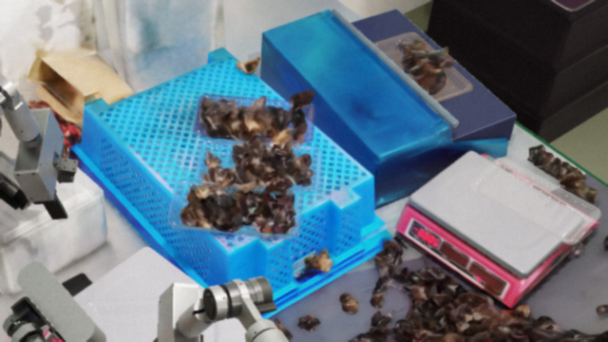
How far is the brown paper container seen at (x=77, y=84) from me, looking through this camera, in centimetres? Leave out the unit.
232
Quick one: depth of the tray seen at (x=503, y=189), in centimetres? Leave out the unit.
219
Camera-to-point at (x=434, y=49) range, in centimetres? Leave out the unit.
253
What distance is the point at (x=63, y=254) from the camera at, in centimetres? Leave out the unit.
207
